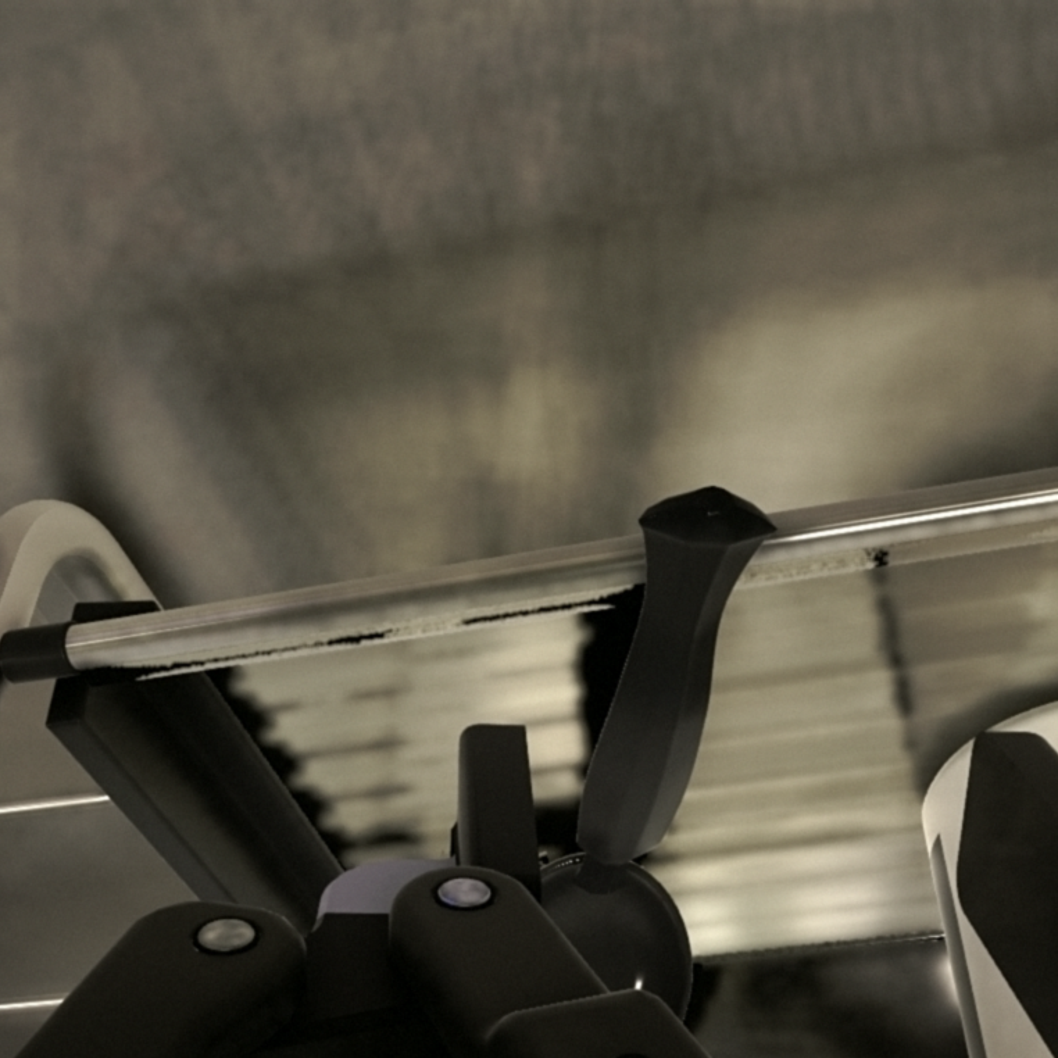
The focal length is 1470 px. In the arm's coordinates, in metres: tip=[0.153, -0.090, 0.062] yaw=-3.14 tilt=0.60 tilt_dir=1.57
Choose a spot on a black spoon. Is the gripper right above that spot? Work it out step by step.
Black spoon: pixel (646, 721)
Going straight down, the gripper lands at: (660, 85)
Gap right in the image ≈ 0.004 m
Gap up in the image ≈ -0.088 m
Image right, in the arm's axes = (cos(yaw), sin(yaw)) = (cos(-3.14), sin(-3.14)) = (-1.000, -0.002)
Image up, in the arm's axes = (-sin(yaw), cos(yaw)) = (0.002, -1.000)
Move = gap right × image right + gap up × image up = 0.004 × (-1.000, -0.002) + (-0.088) × (0.002, -1.000) = (-0.004, 0.088) m
Target = tip + move = (0.153, -0.090) + (-0.004, 0.088) = (0.149, -0.002) m
Distance to move = √((-0.004)² + 0.088²) = 0.088 m
Lined up (within 0.02 m)? 0.088 ≥ 0.02, so no
